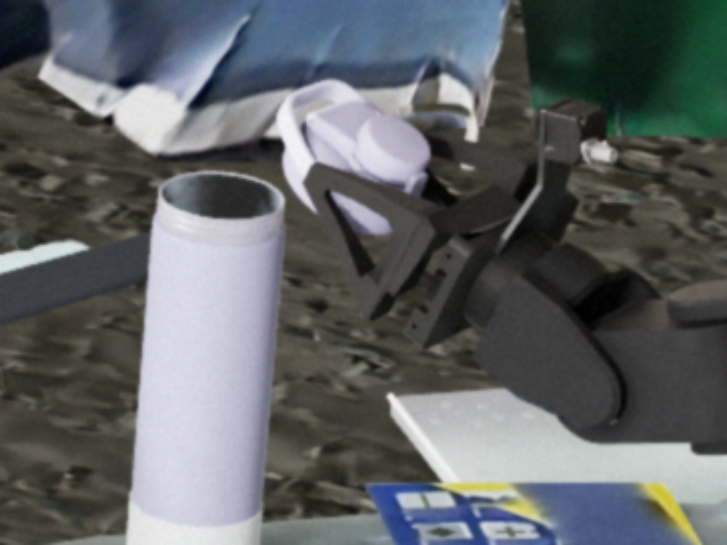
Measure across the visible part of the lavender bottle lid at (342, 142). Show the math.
Actual span ≈ 6.7 cm
Edge pixels: (284, 153), (416, 130)
Span in pixels = √((416 − 284)² + (153 − 130)²) = 134 px
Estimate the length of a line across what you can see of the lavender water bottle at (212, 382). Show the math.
Actual span ≈ 6.7 cm
Edge pixels: (140, 376), (271, 387)
Span in pixels = √((271 − 140)² + (387 − 376)²) = 131 px
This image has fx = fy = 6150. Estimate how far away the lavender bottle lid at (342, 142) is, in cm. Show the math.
Depth = focal length × actual span / span in pixels = 6150 × 6.7 / 134 = 307.5 cm
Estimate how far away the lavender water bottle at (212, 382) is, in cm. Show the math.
Depth = focal length × actual span / span in pixels = 6150 × 6.7 / 131 = 314.5 cm
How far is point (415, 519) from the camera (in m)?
3.277
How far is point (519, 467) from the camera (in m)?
3.716
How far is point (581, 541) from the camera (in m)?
3.273
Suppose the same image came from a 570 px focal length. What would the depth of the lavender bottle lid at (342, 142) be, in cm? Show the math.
Depth = focal length × actual span / span in pixels = 570 × 6.7 / 134 = 28.5 cm
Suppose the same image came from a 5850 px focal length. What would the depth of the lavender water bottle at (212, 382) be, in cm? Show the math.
Depth = focal length × actual span / span in pixels = 5850 × 6.7 / 131 = 299.2 cm
